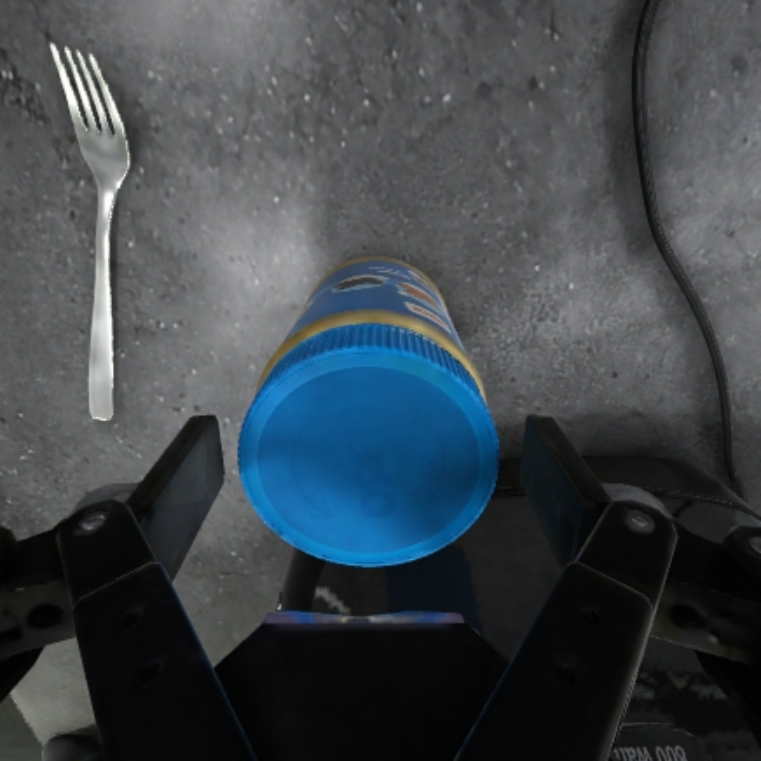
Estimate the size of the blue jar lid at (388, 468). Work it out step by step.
Physical size ~ 7.3 cm
Opposite edges: (279, 359), (457, 537)
Size in the image = sqrt((457 - 279)**2 + (537 - 359)**2) = 252 px
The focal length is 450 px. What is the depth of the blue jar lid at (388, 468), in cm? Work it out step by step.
Depth = focal length * physical size / size in the image = 450 * 7.3 / 252 = 13.0 cm
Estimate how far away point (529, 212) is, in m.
0.218
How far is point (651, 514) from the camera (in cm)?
8.3
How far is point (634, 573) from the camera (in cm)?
7.0
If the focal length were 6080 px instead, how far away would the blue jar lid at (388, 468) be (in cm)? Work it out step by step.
Depth = focal length * physical size / size in the image = 6080 * 7.3 / 252 = 176.1 cm
